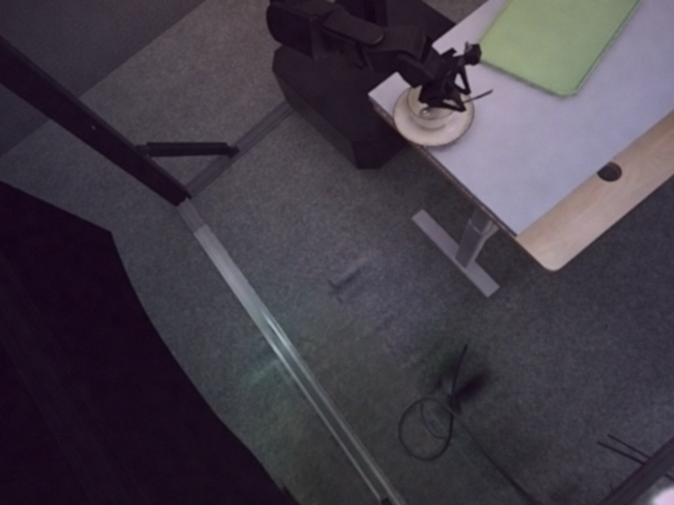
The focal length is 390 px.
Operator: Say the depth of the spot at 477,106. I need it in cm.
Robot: Approx. 92.3 cm.
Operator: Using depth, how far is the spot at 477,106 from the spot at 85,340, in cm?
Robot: Approx. 127.5 cm.
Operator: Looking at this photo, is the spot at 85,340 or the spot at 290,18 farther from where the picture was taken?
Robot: The spot at 85,340.
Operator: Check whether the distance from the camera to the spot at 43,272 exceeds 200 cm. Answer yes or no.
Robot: No.
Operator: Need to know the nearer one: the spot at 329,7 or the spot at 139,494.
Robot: The spot at 139,494.
